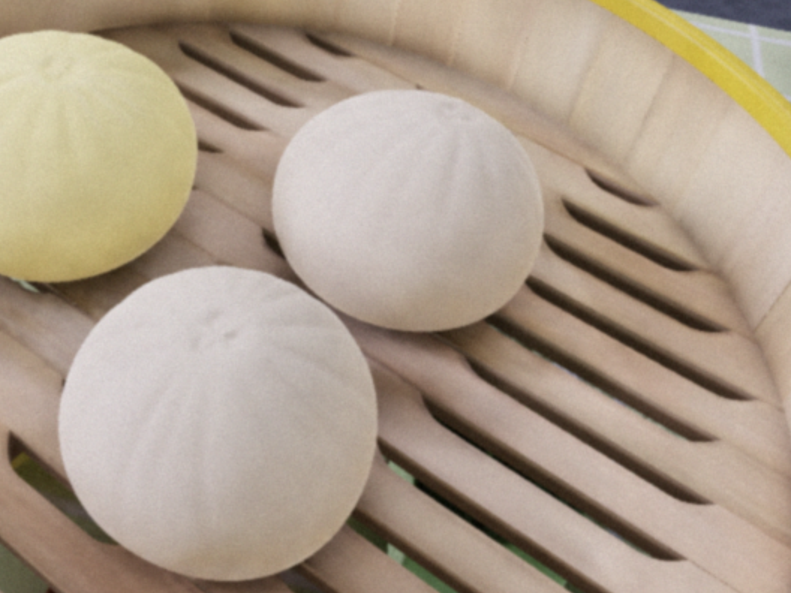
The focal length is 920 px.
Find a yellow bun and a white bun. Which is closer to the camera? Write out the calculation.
Yellow bun: pixel (21, 144), depth: about 16.4 cm
White bun: pixel (252, 409), depth: about 12.7 cm
Comparison: 12.7 < 16.4
Closer: white bun
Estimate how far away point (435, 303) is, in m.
0.166
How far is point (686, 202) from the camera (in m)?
0.208
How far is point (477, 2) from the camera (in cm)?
23.2
